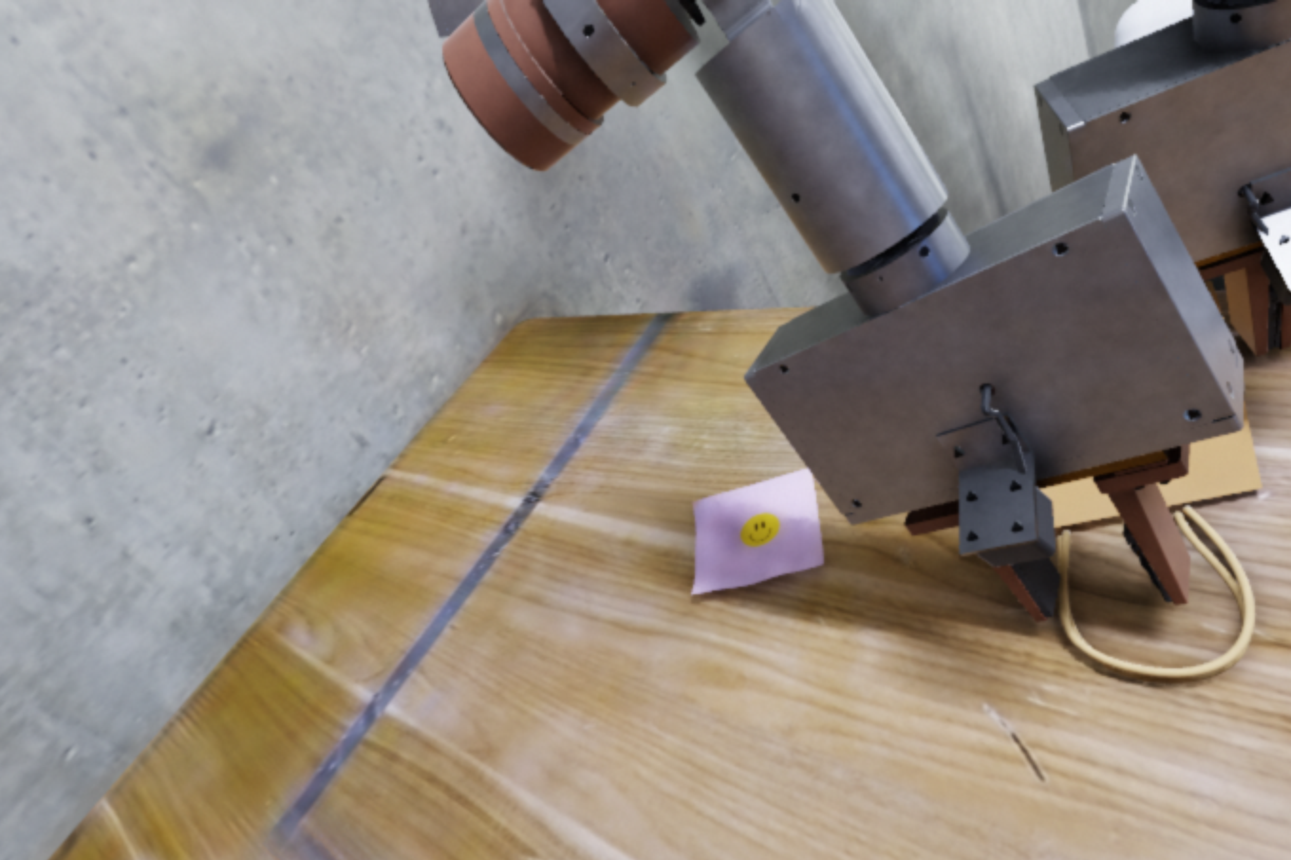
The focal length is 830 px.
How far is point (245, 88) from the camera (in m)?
0.68
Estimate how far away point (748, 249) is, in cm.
109.1
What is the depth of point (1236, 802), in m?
0.28
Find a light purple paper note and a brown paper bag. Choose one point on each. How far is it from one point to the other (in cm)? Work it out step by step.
Light purple paper note: pixel (773, 540), depth ≈ 47.4 cm
Brown paper bag: pixel (1248, 619), depth ≈ 31.3 cm
Offset in the image plane ≈ 14.6 cm
Depth offset = 47.4 − 31.3 = 16.1 cm
Distance = √(offset in the image plane² + depth offset²) = √(14.6² + 16.1²) = 21.7 cm
